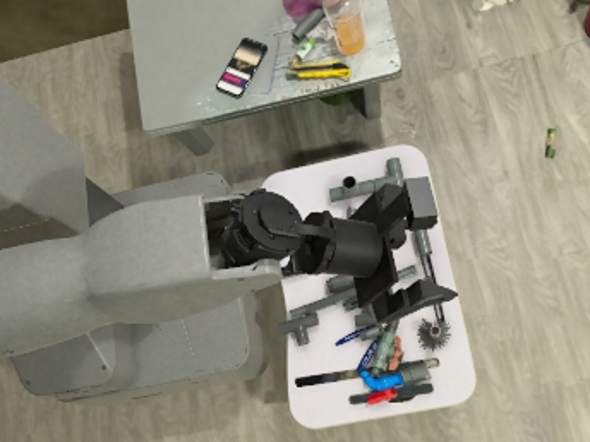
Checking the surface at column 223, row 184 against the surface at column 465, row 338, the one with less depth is the surface at column 465, row 338.
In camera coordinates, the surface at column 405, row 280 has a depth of 1.4 m.
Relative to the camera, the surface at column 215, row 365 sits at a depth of 1.5 m.
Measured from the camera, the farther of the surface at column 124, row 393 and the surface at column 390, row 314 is the surface at column 124, row 393.
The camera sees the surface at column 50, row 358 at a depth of 1.4 m.
